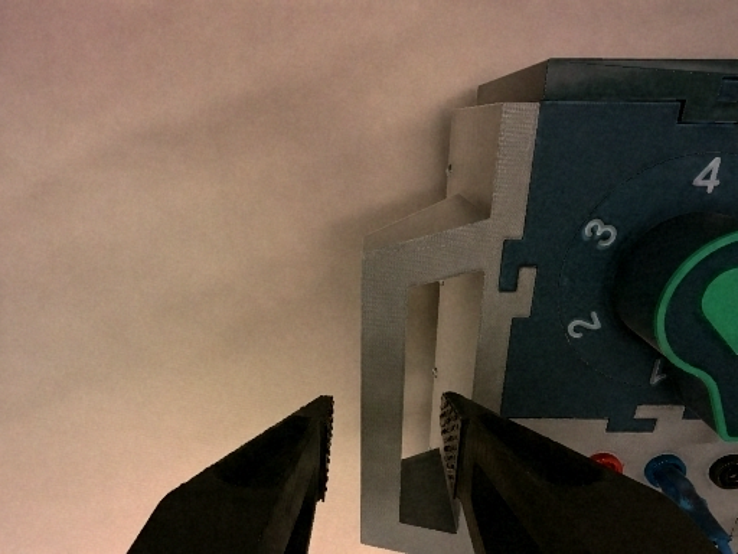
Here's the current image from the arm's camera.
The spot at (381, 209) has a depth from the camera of 205 millimetres.
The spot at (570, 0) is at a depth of 177 millimetres.
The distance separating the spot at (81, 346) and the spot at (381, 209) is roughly 174 millimetres.
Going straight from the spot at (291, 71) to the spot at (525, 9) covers 100 millimetres.
